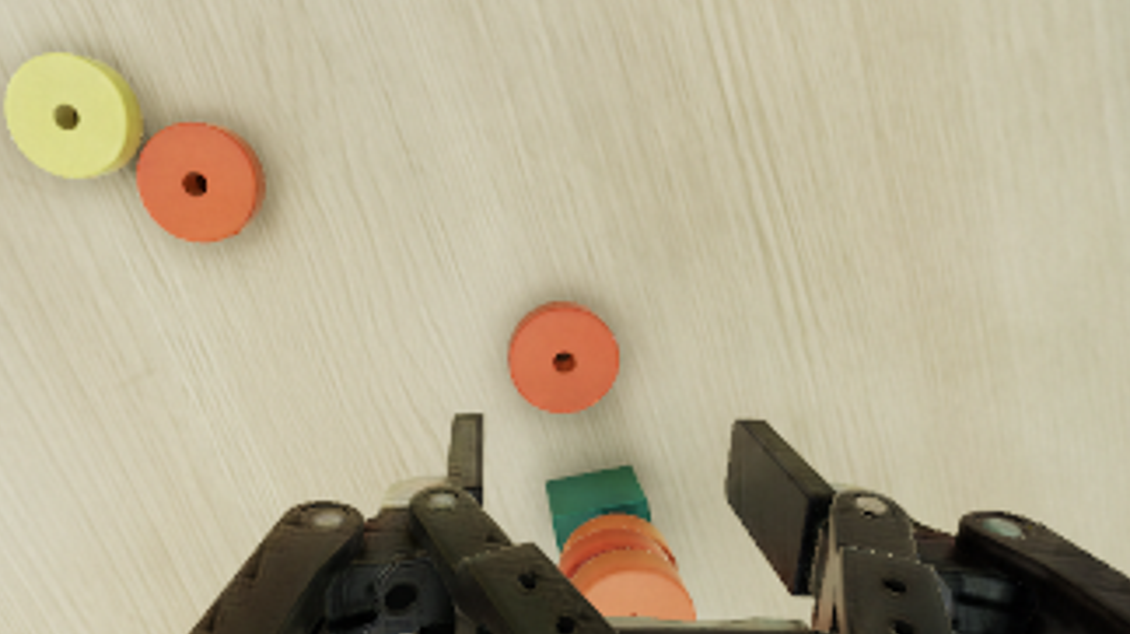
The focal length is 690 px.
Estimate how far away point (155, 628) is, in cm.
26.0
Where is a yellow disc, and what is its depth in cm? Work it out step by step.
Position in the image: (85, 141)
Edges: (73, 53), (73, 178)
Size in pixels = 178 - 53 = 125 px
True size ≈ 3.6 cm
Depth = focal length * true size / size in pixels = 690 * 3.6 / 125 = 19.9 cm
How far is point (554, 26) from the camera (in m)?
0.207
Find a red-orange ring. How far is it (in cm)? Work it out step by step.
Position in the image: (596, 355)
Edges: (508, 357), (619, 357)
Size in pixels = 619 - 508 = 111 px
True size ≈ 3.6 cm
Depth = focal length * true size / size in pixels = 690 * 3.6 / 111 = 22.4 cm
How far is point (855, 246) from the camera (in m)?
0.224
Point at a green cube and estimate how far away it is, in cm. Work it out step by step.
Position in the image: (568, 495)
Edges: (549, 517), (647, 497)
Size in pixels = sqrt((647 - 549)^2 + (517 - 497)^2) = 100 px
True size ≈ 3.2 cm
Depth = focal length * true size / size in pixels = 690 * 3.2 / 100 = 22.1 cm
